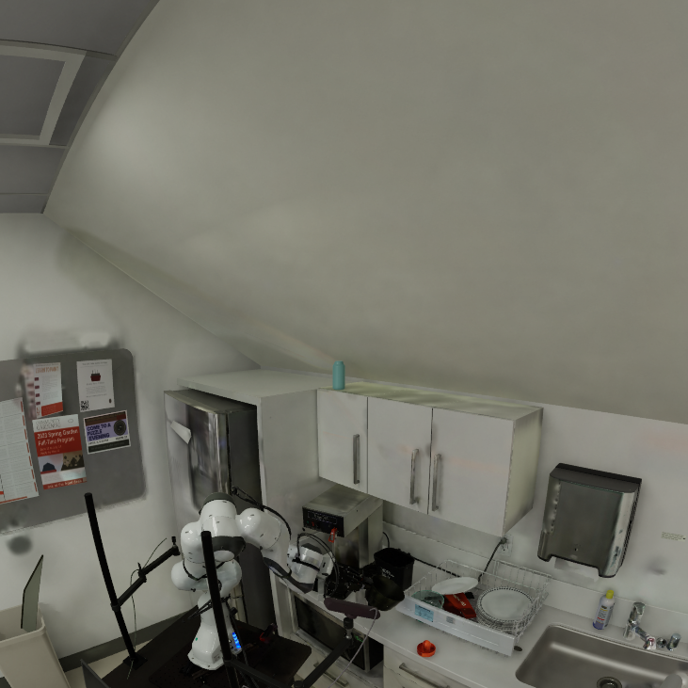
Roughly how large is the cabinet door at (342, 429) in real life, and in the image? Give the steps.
Real size ≈ 45.5 cm
Endpoints: (341, 484), (343, 392)
Size in pixels = √((343 − 341)² + (484 − 392)²) = 92 px
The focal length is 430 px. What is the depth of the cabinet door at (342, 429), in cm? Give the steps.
Distance from the camera = focal length × real size ÷ size in pixels = 430 × 45.5 ÷ 92 = 212.7 cm
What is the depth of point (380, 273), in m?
1.231
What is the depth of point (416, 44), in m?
0.508
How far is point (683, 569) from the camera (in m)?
1.390
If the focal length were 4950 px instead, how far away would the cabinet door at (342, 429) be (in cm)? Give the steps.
Distance from the camera = focal length × real size ÷ size in pixels = 4950 × 45.5 ÷ 92 = 2448.1 cm
